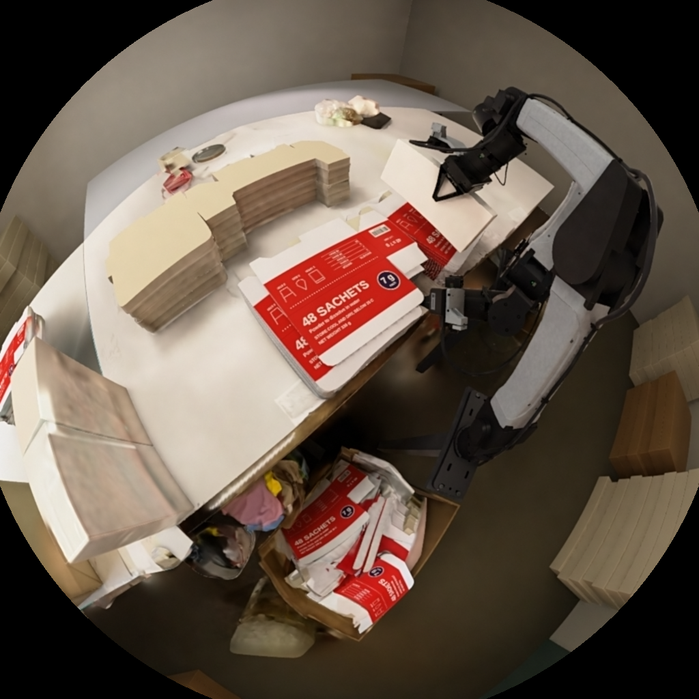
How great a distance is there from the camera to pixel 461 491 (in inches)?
15.05

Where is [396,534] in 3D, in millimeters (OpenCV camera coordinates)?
(136, 531, 600)

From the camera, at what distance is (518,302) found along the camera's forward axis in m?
0.304

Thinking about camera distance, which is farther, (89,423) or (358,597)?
(358,597)

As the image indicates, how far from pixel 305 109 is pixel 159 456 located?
1691 mm

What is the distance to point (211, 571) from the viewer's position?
453mm

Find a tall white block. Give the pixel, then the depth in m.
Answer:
[78, 405], 0.225 m

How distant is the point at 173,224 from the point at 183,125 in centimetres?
148.3

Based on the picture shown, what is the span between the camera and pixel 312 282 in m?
0.447

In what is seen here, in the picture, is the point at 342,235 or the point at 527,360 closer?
the point at 527,360

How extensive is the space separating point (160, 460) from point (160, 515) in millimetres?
154

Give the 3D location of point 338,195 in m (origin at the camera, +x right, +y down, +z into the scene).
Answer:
(-0.031, -0.418, 0.617)

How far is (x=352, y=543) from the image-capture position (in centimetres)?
57.8

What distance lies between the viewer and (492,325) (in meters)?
0.334

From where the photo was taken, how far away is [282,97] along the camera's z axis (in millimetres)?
1128

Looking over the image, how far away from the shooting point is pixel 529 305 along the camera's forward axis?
0.296 metres

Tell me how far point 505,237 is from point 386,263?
50.8 cm

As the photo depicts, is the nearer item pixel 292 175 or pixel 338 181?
pixel 292 175
